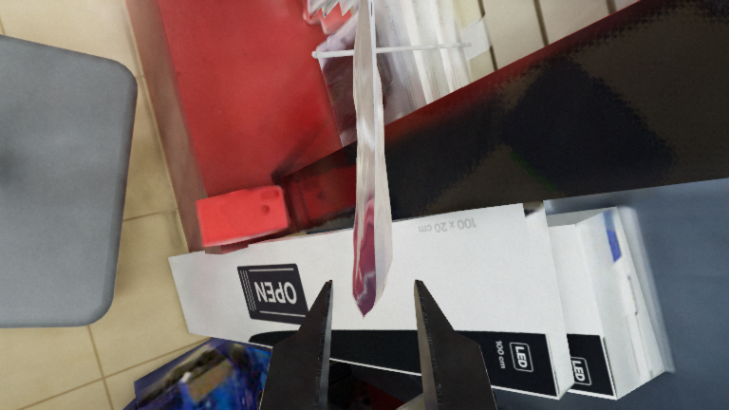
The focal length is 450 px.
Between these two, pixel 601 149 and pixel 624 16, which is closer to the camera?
pixel 624 16

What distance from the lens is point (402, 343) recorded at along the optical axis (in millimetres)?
628

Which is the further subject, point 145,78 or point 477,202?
point 145,78

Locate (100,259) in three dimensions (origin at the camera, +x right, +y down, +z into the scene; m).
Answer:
(-0.542, 0.112, 0.931)

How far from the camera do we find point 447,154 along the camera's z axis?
470mm

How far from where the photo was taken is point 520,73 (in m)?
0.369

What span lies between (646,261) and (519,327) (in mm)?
176

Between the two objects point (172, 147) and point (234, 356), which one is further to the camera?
point (234, 356)

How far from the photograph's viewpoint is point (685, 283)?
1.614 feet

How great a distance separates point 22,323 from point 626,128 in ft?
3.396

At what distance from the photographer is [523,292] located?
1.552ft

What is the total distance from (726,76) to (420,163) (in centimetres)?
29.6

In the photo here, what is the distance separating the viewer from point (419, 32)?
2.422ft

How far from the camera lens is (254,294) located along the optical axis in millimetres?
903

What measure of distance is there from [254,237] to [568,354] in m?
0.572

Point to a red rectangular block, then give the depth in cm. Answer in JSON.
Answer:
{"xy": [225, 209], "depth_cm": 83.2}

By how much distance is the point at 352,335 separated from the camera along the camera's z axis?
2.320 feet

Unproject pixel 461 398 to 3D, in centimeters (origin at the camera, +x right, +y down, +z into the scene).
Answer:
(2.2, 4.4, 10.4)
